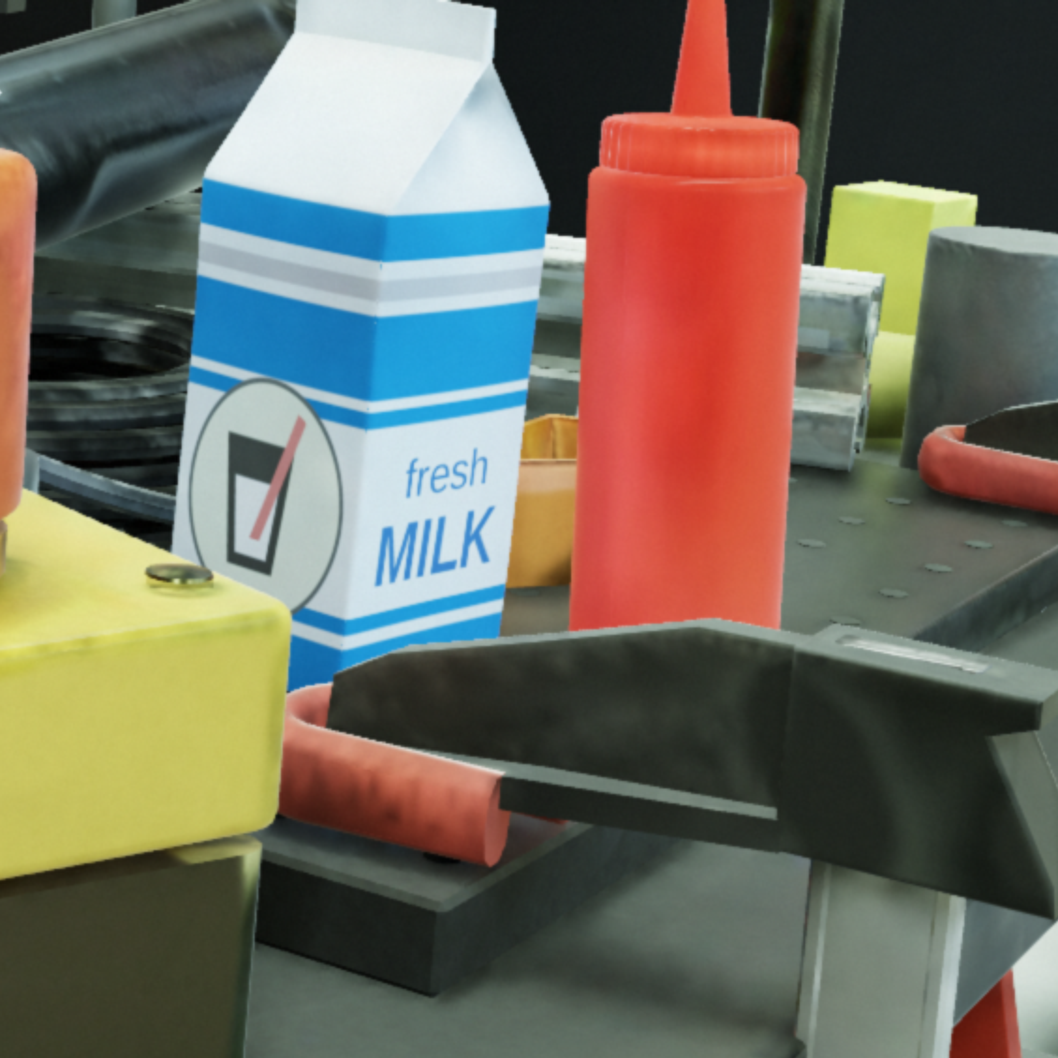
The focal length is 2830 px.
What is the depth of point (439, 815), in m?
0.361
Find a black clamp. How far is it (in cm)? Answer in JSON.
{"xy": [843, 772], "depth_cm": 34.1}
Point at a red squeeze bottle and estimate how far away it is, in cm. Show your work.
Location: (675, 485)
Edges: (582, 312), (797, 322)
Apparent size = √((797 - 582)² + (322 - 312)²) = 215 px
Real size ≈ 3.4 cm
Distance = focal length × real size / apparent size = 2830 × 3.4 / 215 = 44.8 cm
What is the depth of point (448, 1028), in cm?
34.9
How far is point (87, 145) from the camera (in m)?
0.582
